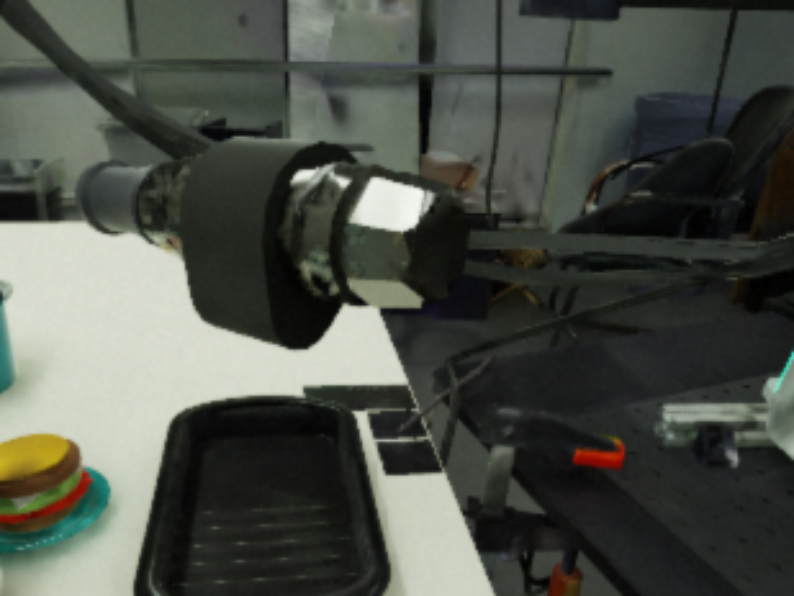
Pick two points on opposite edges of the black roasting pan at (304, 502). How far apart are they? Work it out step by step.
Real size ≈ 15.2 cm
Edge pixels: (149, 515), (377, 515)
Size in pixels = 377 − 149 = 228 px
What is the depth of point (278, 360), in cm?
72.0
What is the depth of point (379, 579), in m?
0.404
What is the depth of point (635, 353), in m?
0.698
